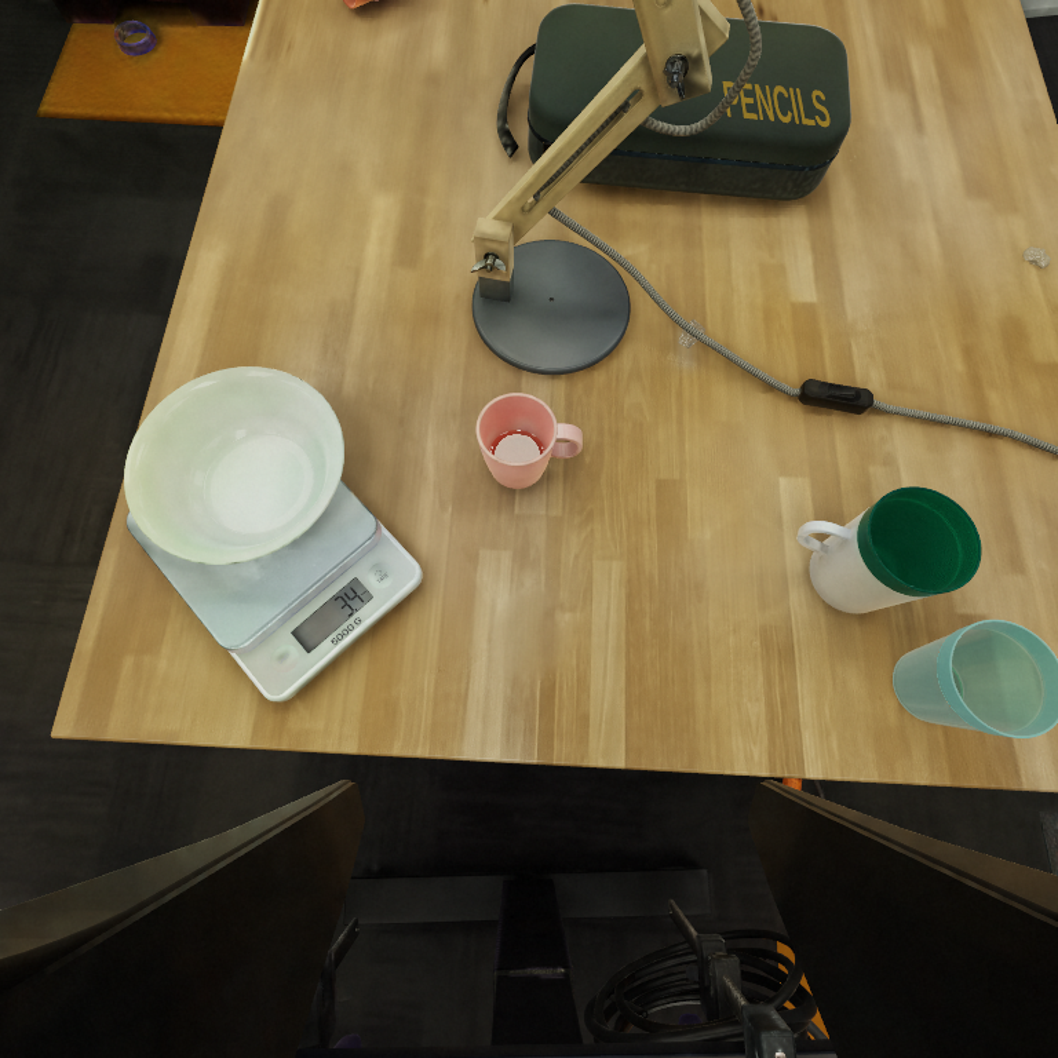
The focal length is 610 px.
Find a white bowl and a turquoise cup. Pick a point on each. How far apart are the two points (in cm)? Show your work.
White bowl: pixel (248, 498), depth ≈ 48.0 cm
Turquoise cup: pixel (996, 663), depth ≈ 43.8 cm
Offset in the image plane ≈ 57.3 cm
Depth offset = 48.0 - 43.8 = 4.2 cm
Distance = sqrt(offset in the image plane^2 + depth offset^2) = sqrt(57.3^2 + 4.2^2) = 57.5 cm
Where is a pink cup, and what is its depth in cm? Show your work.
Position in the image: (506, 433)
Edge pixels: (499, 396), (546, 466)
Size in the image = sqrt((546 - 499)^2 + (466 - 396)^2) = 84 px
Real size ≈ 6.6 cm
Distance = focal length * real size / size in the image = 610 * 6.6 / 84 = 47.9 cm
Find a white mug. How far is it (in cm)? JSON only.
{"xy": [901, 564], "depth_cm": 48.0}
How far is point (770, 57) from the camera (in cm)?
58.2
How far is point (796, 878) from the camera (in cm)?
9.5
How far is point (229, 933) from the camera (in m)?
0.066
